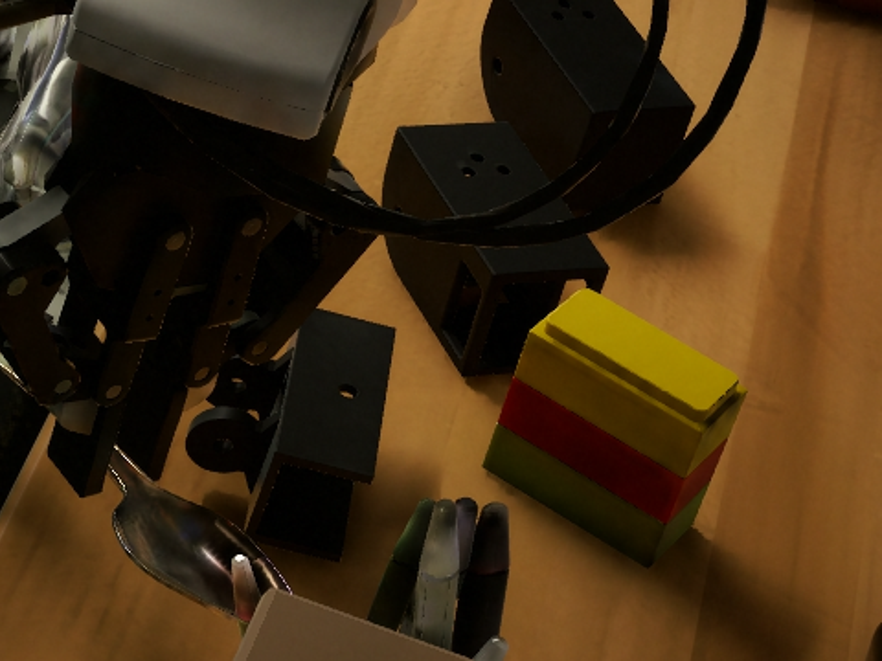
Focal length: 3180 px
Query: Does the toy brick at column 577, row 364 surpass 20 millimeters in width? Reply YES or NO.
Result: YES
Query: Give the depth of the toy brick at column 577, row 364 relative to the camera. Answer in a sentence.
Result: The distance from the camera to the toy brick at column 577, row 364 comes out to 985 millimeters.
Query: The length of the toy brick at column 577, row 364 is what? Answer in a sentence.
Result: Judging from the image, the toy brick at column 577, row 364 is about 69 millimeters long.
